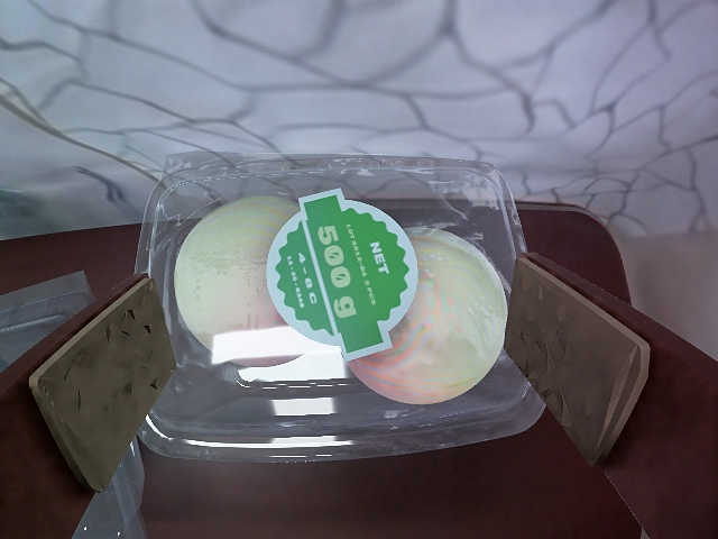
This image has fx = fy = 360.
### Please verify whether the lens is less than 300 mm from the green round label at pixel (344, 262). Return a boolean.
True

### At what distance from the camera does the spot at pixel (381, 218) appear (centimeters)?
12.5 cm.

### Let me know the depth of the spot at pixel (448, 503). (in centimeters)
17.0 cm.

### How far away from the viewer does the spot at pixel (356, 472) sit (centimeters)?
17.3 cm.

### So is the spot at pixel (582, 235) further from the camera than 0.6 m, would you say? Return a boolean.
False

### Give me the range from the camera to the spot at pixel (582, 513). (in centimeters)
16.7 cm.

